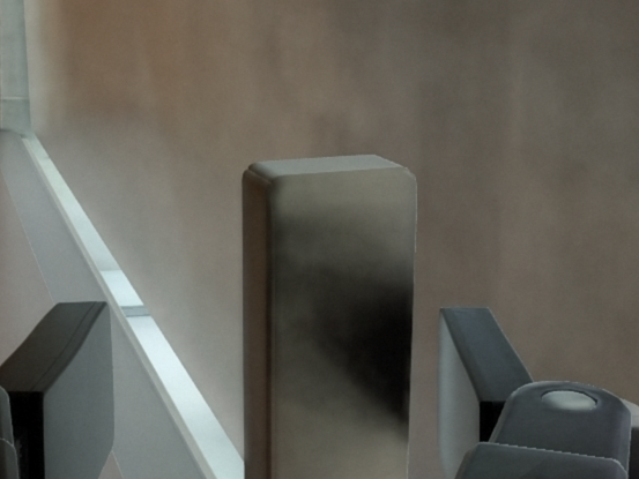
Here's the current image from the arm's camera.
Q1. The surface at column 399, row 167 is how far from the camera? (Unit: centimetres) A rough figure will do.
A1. 14cm.

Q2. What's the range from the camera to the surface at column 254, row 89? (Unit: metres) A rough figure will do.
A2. 0.35m.

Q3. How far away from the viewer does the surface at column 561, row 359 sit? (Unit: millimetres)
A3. 192mm.

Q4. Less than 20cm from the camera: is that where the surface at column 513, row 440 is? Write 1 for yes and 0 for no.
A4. 1

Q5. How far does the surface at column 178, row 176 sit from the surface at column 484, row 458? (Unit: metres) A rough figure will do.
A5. 0.39m.

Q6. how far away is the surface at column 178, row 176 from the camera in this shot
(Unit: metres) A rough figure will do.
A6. 0.46m.

